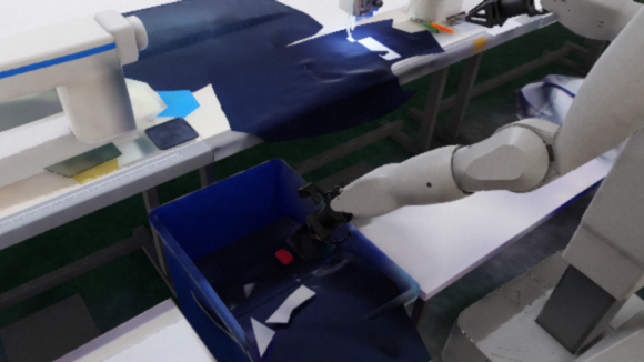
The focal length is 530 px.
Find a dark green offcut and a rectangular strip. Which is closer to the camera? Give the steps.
Dark green offcut: pixel (82, 160), depth ≈ 115.0 cm
Rectangular strip: pixel (372, 43), depth ≈ 153.6 cm
Comparison: 115.0 < 153.6
Answer: dark green offcut
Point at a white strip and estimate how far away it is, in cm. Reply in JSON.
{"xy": [282, 312], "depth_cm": 122.0}
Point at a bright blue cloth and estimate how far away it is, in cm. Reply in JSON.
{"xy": [175, 106], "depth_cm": 130.4}
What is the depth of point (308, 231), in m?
1.44
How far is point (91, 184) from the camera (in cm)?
110.0
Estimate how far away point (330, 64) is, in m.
1.45
